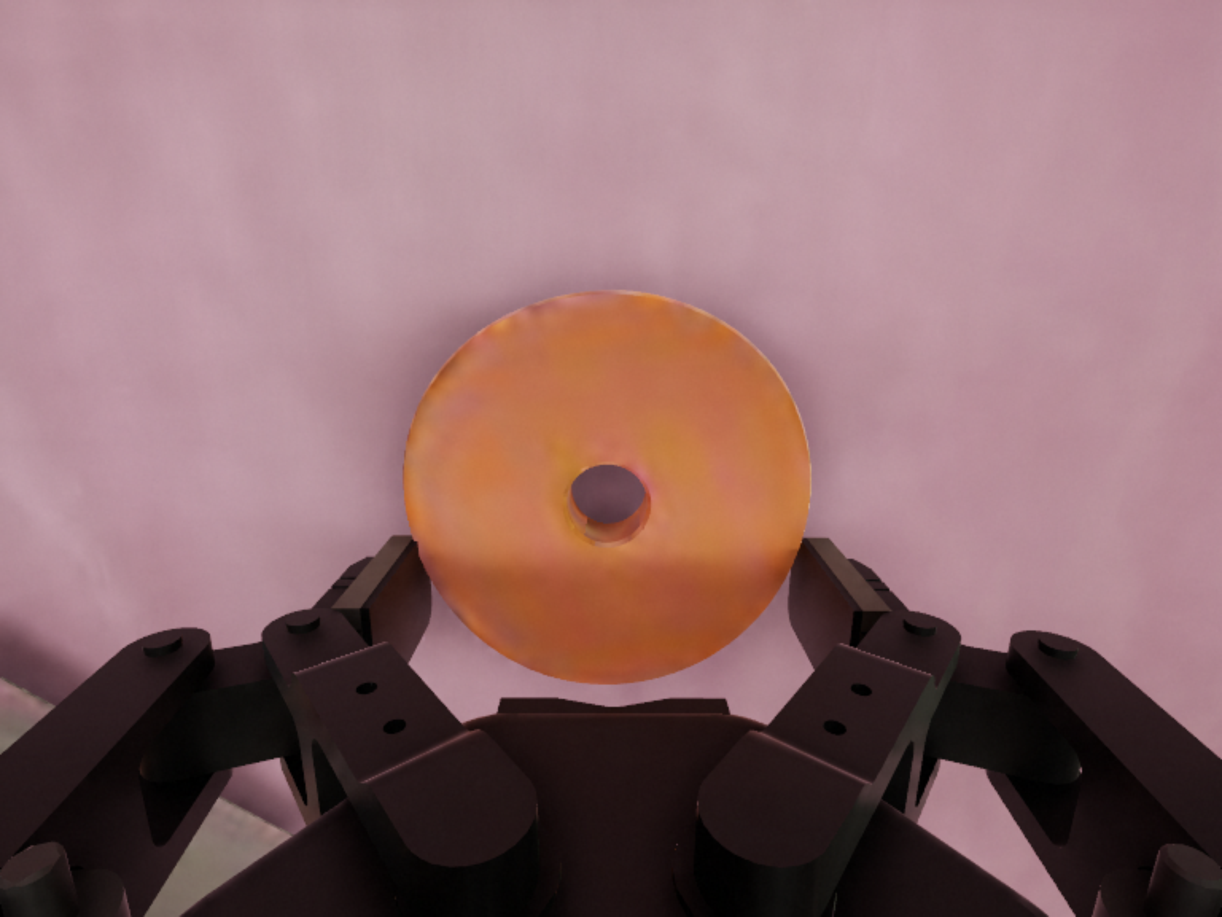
Q: What does the orange disc measure across? Answer in cm. Return JSON.
A: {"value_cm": 8.6}
Q: distance camera the orange disc
Answer in cm. Return JSON.
A: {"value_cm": 13.9}
